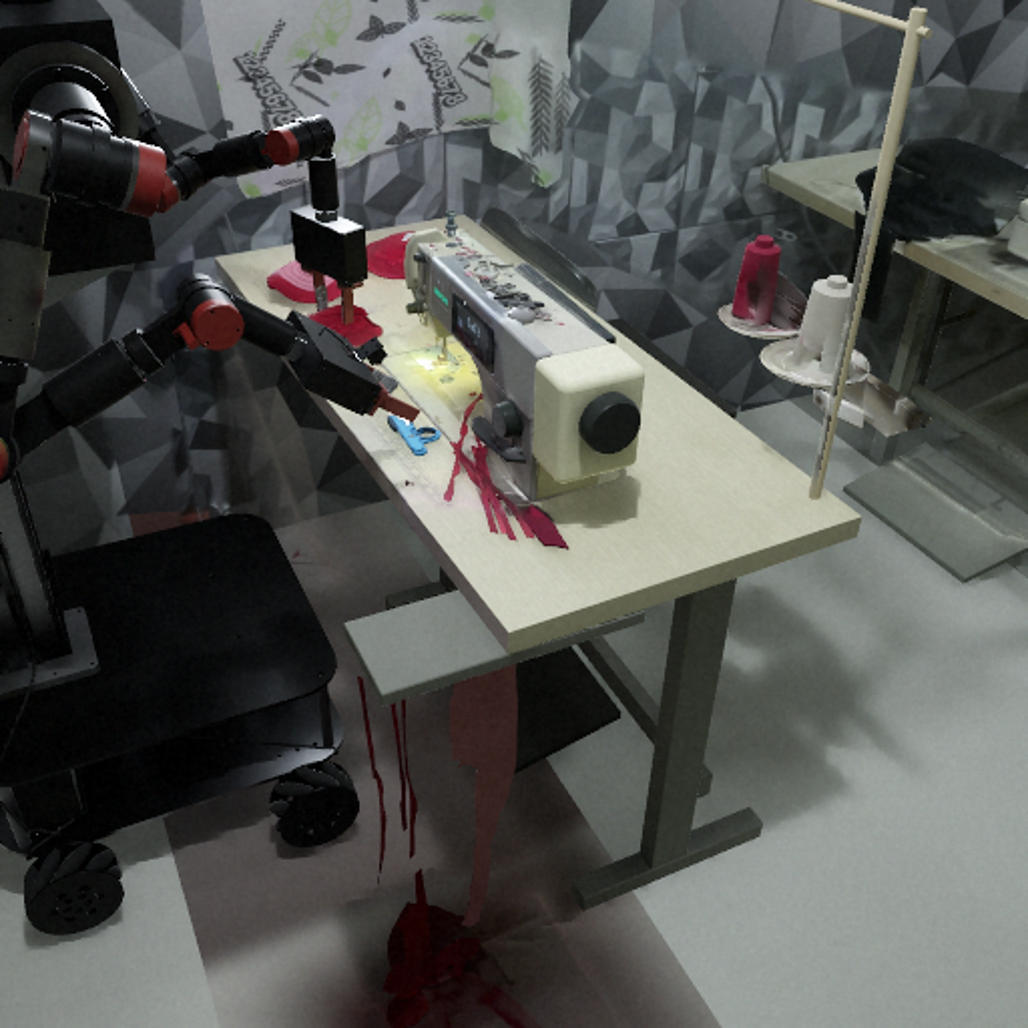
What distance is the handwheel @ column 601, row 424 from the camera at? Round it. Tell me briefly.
1.3 m from the camera.
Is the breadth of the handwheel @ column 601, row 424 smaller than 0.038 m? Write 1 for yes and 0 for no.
0
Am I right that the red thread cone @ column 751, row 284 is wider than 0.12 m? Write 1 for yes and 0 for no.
0
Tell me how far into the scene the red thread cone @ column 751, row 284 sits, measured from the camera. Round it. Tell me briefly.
Around 1.5 m.
